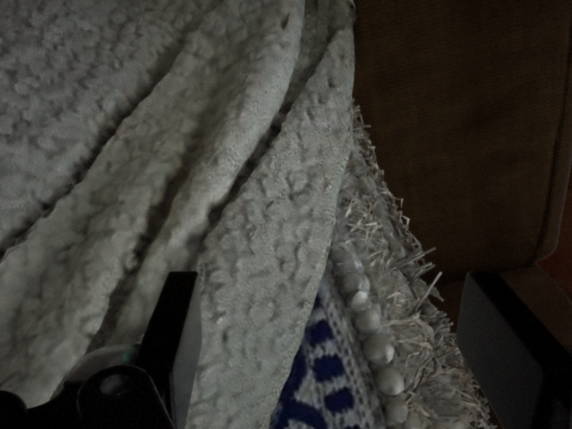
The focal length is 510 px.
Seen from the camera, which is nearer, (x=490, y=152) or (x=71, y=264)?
(x=71, y=264)

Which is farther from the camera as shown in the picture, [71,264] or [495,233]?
[495,233]

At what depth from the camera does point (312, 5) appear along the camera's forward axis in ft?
1.36

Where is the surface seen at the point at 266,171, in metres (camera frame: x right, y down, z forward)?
(-0.012, -0.026, 0.307)

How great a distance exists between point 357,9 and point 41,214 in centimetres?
29.7

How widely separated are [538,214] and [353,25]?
258 millimetres

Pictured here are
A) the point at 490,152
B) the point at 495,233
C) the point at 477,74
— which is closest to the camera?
the point at 477,74

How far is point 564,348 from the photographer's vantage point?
0.313ft

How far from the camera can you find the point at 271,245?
0.29m

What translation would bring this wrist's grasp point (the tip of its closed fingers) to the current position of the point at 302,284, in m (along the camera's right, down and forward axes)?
(-0.001, 0.021, 0.169)

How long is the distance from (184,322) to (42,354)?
0.560ft

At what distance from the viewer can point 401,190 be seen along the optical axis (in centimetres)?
49.0

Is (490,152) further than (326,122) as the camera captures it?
Yes

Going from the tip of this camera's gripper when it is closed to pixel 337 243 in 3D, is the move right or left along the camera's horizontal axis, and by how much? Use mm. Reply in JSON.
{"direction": "right", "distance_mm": 24}

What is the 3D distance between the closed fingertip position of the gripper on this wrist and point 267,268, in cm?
15.9

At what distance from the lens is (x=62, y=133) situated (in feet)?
0.97

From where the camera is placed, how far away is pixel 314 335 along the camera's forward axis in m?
0.32

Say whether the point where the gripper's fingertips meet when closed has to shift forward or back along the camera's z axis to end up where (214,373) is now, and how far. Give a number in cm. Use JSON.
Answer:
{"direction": "forward", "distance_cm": 12.6}

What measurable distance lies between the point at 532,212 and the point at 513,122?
9.7 cm

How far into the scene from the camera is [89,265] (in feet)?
0.84

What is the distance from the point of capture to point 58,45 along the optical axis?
338mm

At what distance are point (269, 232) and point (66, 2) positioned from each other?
0.24m

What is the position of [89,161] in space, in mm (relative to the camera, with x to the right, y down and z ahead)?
(-121, -32, 309)

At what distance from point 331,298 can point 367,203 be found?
3.18 inches

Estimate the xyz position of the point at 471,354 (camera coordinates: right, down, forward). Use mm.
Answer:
(43, 33, 120)

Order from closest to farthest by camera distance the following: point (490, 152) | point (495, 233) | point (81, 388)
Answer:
point (81, 388), point (490, 152), point (495, 233)

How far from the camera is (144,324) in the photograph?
263 mm
